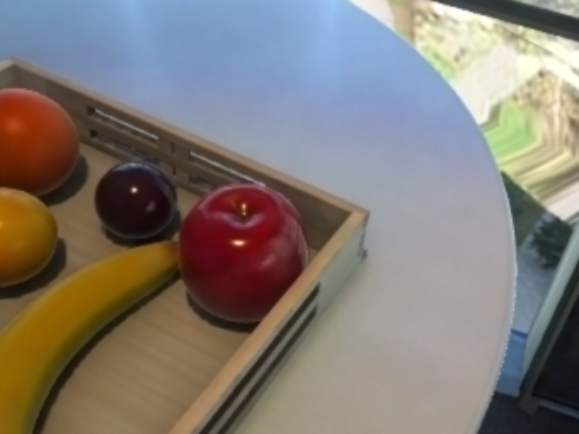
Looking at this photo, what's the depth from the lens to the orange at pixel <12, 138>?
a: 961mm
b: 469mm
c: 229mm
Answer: b
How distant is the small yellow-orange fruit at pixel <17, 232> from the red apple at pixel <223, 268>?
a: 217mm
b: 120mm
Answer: b
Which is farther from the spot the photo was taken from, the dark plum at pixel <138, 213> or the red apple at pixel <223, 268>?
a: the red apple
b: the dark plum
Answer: b
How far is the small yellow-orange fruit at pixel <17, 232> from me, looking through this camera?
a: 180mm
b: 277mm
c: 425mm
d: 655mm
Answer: c
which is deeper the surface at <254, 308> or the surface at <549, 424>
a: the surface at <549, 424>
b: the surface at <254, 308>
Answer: a
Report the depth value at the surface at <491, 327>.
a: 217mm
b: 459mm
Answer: b
